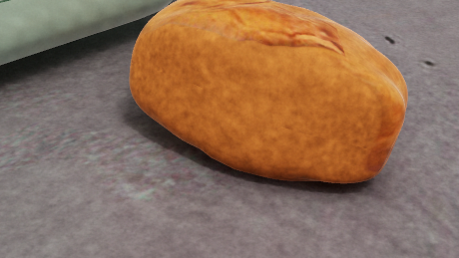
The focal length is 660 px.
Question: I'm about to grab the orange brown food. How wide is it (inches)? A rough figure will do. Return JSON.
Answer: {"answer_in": 2}

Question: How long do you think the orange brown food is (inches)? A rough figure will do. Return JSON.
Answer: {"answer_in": 3}

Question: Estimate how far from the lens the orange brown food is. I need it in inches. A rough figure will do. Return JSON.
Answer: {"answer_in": 8}

